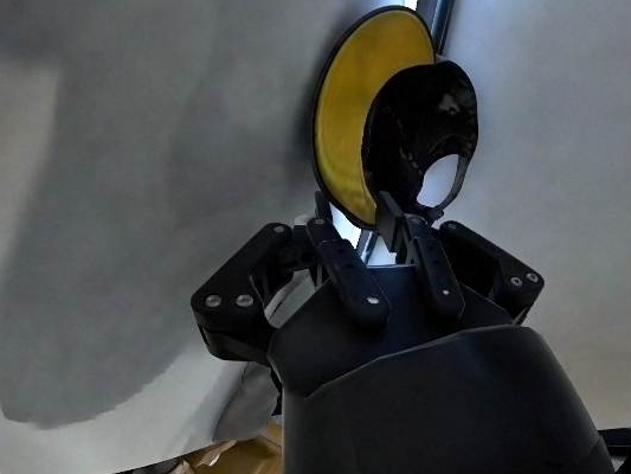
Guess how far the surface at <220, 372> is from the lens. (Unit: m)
0.194 m
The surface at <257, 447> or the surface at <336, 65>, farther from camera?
the surface at <257, 447>
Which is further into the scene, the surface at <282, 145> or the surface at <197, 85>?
the surface at <282, 145>
